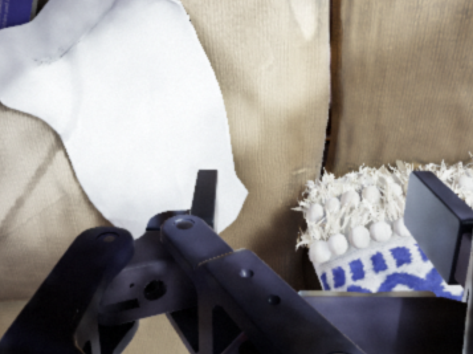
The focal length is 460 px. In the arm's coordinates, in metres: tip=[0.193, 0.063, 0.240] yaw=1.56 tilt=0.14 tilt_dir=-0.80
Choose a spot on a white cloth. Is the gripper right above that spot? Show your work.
White cloth: at (88, 80)
Where the gripper would land: (293, 28)
Offset right in the image ≈ -0.207 m
Offset up in the image ≈ -0.059 m
Image right, in the arm's axes = (cos(yaw), sin(yaw)) = (cos(1.56), sin(1.56)) = (0.011, 1.000)
Image up, in the arm's axes = (-sin(yaw), cos(yaw)) = (-1.000, 0.011)
Move = offset right × image right + offset up × image up = -0.207 × (0.011, 1.000) + (-0.059) × (-1.000, 0.011) = (0.057, -0.208) m
New position = tip + move = (0.193, 0.063) + (0.057, -0.208) = (0.250, -0.145) m
Length of the move = √(0.057² + (-0.208)²) = 0.216 m
Lined up (within 0.02 m)? 0.216 ≥ 0.02, so no
